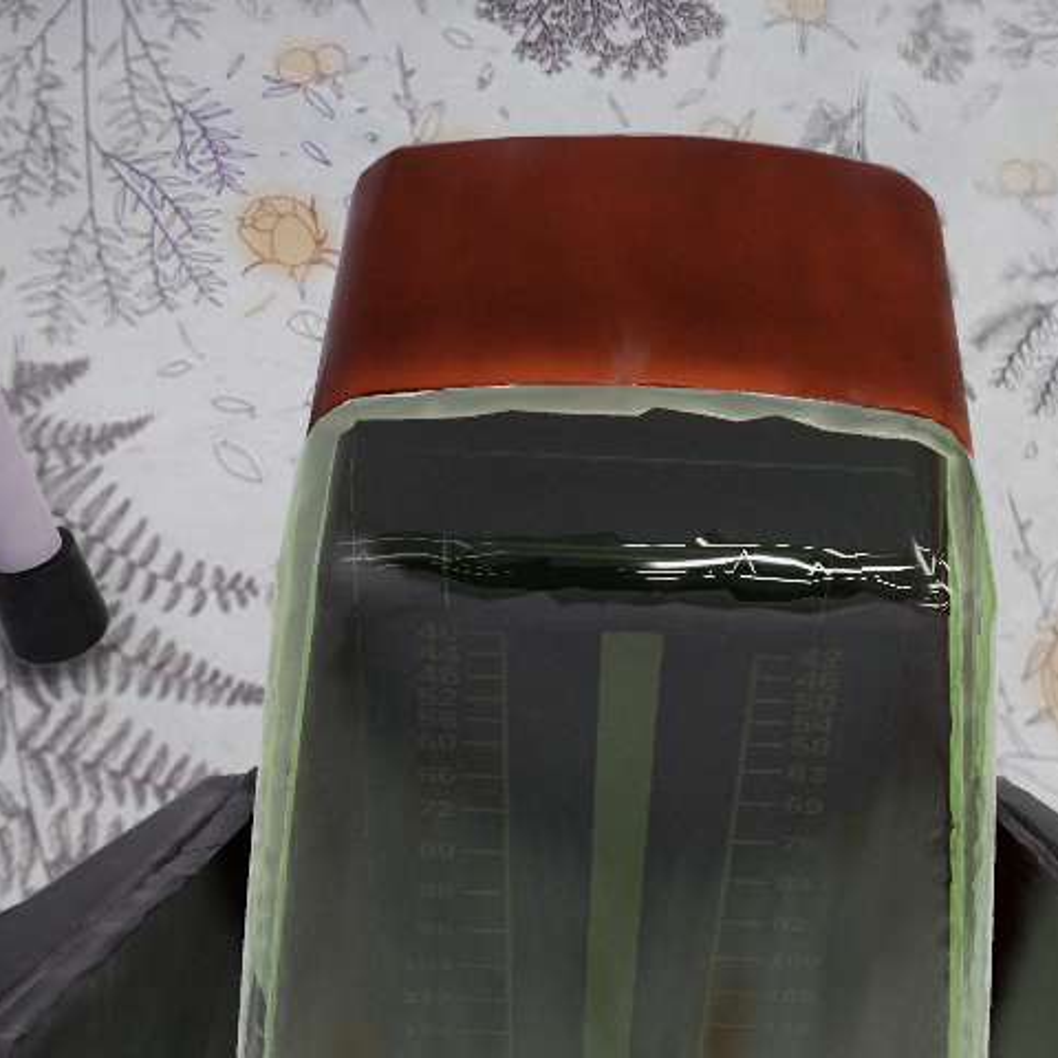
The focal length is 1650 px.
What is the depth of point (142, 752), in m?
0.317
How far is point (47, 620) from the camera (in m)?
0.306
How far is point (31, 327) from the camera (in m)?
0.351
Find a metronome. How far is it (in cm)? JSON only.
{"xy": [426, 311], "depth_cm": 9.7}
